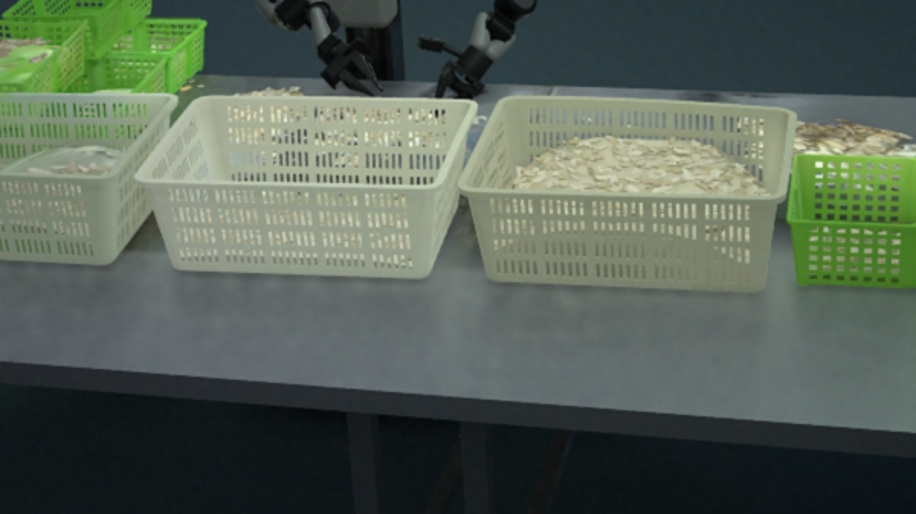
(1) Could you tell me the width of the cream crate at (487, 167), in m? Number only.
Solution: 0.51
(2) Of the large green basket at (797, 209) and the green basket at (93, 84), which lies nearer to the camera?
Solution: large green basket
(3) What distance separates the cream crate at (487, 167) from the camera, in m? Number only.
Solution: 3.27
